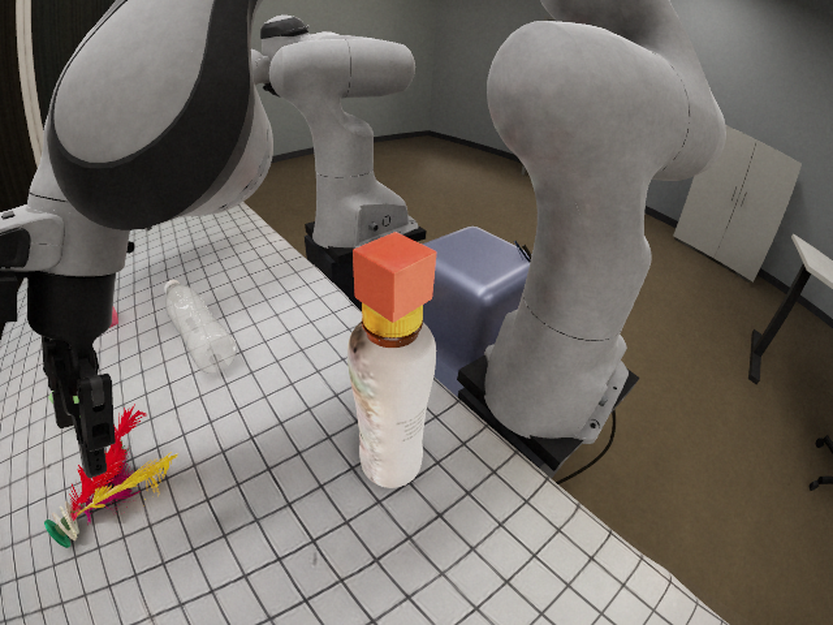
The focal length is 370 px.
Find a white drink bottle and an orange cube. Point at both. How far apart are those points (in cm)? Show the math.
White drink bottle: pixel (395, 412), depth ≈ 25.3 cm
Orange cube: pixel (396, 280), depth ≈ 19.4 cm
Gap in the image plane ≈ 8.8 cm
Depth gap = 25.3 - 19.4 = 5.9 cm
Distance = √(gap in the image plane² + depth gap²) = √(8.8² + 5.9²) = 10.6 cm
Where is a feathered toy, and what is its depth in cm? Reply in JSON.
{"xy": [113, 455], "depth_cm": 27.9}
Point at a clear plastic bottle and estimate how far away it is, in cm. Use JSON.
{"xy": [194, 333], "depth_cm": 41.2}
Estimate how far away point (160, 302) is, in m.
0.55
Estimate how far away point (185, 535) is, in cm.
26.5
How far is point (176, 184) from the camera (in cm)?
10.9
